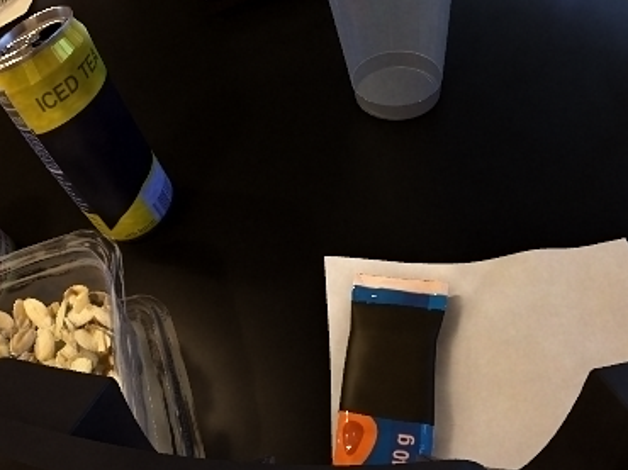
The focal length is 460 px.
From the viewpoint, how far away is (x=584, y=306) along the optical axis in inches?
7.86

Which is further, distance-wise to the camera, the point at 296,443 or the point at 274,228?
the point at 274,228

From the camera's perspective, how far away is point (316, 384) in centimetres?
21.3

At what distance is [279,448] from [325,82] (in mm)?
257

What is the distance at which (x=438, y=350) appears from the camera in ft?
0.674

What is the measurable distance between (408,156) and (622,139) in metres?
0.149

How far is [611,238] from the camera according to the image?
0.720 feet

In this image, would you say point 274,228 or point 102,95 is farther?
point 274,228

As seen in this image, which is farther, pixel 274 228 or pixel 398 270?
pixel 274 228

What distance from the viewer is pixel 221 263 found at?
26.1 cm

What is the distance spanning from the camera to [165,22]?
1.471 ft

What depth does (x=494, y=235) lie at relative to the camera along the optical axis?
0.780 feet

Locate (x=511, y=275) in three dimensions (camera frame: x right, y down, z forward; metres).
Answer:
(0.098, 0.023, 0.216)

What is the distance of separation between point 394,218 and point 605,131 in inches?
6.30

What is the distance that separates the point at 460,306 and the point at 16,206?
1.107 feet

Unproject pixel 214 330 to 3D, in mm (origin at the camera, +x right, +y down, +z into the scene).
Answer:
(-52, 51, 238)

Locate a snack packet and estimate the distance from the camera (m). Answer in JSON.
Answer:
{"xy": [394, 345], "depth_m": 0.199}

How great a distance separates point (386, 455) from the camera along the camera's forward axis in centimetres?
17.3

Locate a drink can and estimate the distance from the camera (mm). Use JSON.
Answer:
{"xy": [41, 72], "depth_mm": 169}
